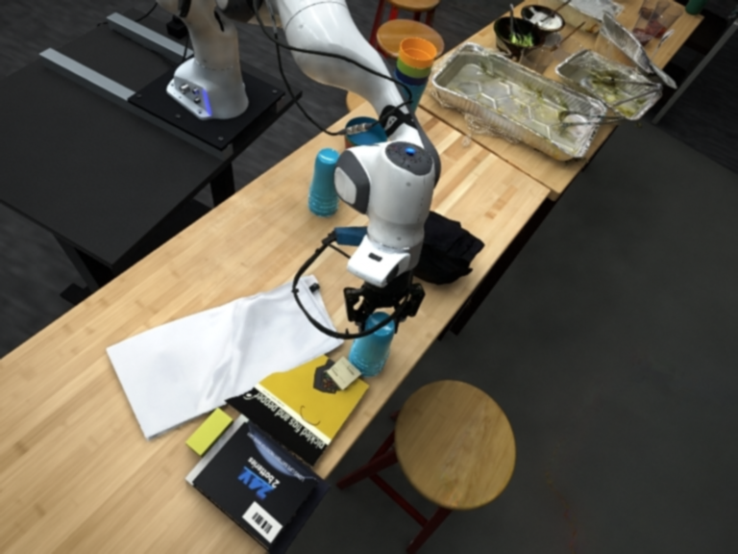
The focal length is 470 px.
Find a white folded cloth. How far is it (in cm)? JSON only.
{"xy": [229, 344], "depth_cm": 90.9}
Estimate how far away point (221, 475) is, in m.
0.77
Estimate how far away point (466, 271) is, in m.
1.04
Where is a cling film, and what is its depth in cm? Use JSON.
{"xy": [471, 120], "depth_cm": 142.0}
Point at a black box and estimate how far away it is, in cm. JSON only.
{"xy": [268, 485], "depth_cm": 77.1}
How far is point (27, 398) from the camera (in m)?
0.83
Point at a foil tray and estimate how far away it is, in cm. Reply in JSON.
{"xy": [621, 39], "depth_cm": 166.1}
